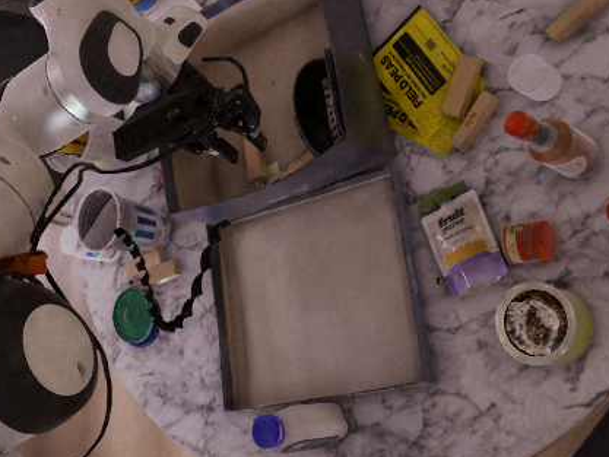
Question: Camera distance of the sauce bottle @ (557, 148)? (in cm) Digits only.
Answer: 93.6

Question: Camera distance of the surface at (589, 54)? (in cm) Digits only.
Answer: 104.0

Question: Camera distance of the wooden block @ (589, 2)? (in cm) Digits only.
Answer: 102.1

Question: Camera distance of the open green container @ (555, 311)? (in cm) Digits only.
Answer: 97.5

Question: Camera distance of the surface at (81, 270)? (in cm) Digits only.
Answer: 148.7

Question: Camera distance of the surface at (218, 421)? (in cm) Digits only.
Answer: 127.1

